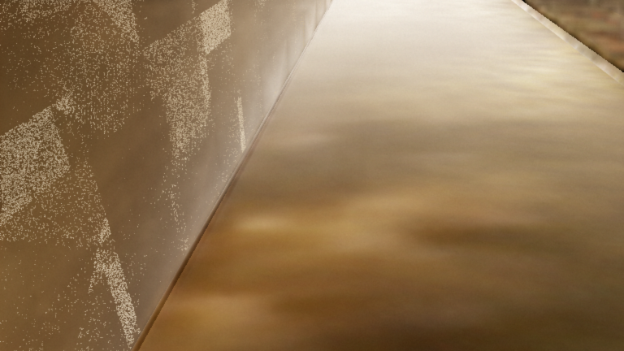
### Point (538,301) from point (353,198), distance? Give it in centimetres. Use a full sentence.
Going straight from point (538,301) to point (353,198) covers 5.4 centimetres.

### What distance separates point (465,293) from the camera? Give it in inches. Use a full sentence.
Along the camera's viewing axis, point (465,293) is 3.9 inches out.

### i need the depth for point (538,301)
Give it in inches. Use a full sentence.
The distance from the camera to point (538,301) is 3.8 inches.

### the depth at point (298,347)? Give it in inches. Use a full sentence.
The distance from the camera to point (298,347) is 3.4 inches.

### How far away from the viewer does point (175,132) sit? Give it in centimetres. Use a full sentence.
From where the picture was taken, point (175,132) is about 9.5 centimetres away.

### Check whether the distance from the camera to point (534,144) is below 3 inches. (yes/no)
no

